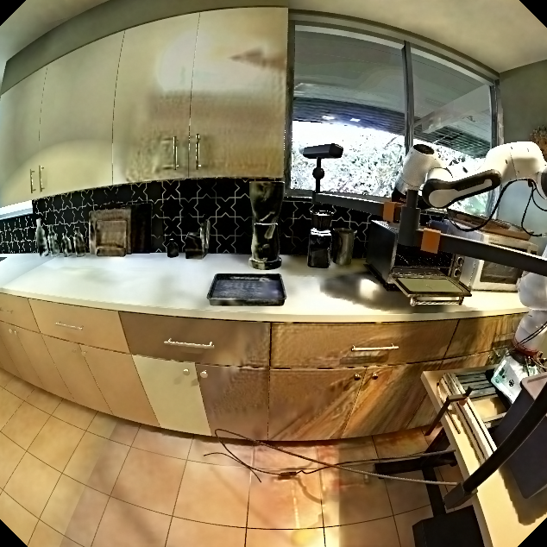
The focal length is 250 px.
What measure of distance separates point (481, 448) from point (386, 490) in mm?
843

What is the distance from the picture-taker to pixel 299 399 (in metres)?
1.005

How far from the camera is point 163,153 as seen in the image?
900 mm

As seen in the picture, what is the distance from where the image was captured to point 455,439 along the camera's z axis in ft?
1.515

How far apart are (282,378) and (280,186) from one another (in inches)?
32.37

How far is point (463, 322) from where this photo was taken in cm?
86.4

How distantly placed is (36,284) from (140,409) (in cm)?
87.8

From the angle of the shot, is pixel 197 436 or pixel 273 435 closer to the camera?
pixel 273 435

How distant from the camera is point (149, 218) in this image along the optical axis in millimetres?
1341

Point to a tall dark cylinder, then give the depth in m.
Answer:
[261, 225], 1.156 m

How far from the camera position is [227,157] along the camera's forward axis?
2.999 feet

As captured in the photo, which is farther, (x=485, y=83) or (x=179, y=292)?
(x=485, y=83)

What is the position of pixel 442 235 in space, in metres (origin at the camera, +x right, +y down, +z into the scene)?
(0.221, -0.050, 0.279)

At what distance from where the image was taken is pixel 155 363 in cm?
94.8

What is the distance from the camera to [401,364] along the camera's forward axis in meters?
0.941

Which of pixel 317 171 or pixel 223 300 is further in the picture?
pixel 223 300

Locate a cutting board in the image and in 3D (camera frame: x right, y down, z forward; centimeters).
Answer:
(117,212), at (-94.1, -36.7, 130.2)

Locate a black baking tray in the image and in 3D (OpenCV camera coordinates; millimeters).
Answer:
(218, 296), at (-206, 86, 937)

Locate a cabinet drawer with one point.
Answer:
(333, 347)

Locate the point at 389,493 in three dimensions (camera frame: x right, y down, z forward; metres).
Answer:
(0.604, 1.142, 0.866)

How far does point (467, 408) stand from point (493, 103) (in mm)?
2089
